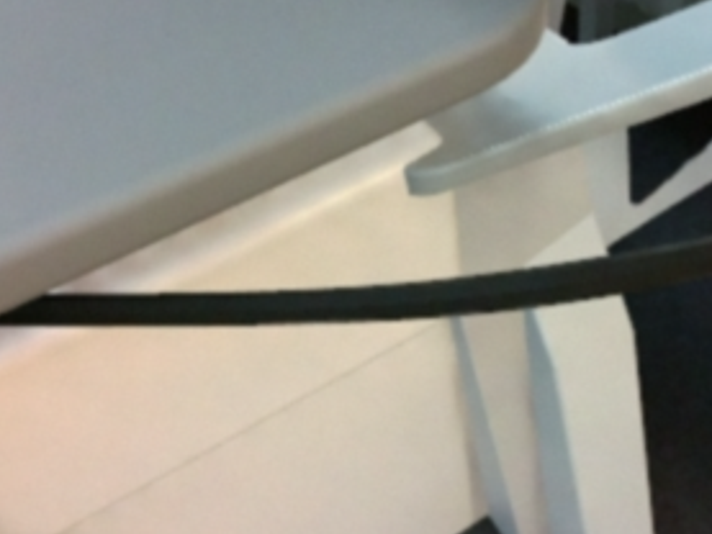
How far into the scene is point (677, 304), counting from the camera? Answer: Relative to the camera, point (677, 304) sits at a depth of 40 inches.
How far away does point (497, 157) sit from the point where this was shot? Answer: Point (497, 157) appears at a camera distance of 11 inches.
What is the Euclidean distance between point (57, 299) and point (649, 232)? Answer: Measured point to point, point (57, 299) and point (649, 232) are 44 inches apart.
